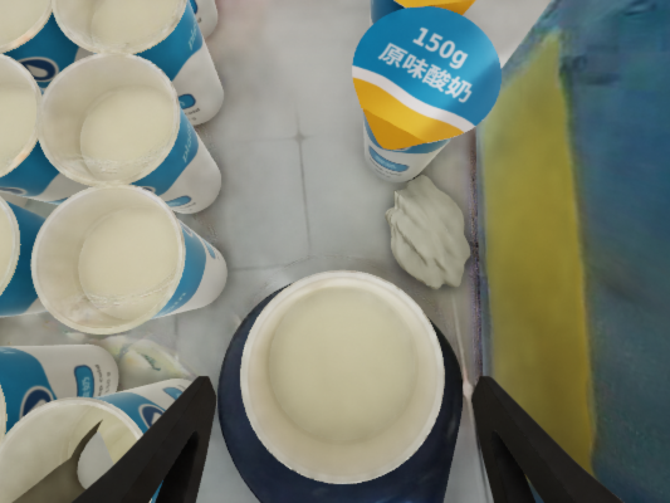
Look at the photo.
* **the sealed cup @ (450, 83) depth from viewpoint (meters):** 0.164
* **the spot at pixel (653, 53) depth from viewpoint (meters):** 0.104
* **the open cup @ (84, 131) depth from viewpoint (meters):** 0.186
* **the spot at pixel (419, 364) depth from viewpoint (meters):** 0.130
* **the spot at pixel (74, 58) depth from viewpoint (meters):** 0.202
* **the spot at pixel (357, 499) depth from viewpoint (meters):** 0.189
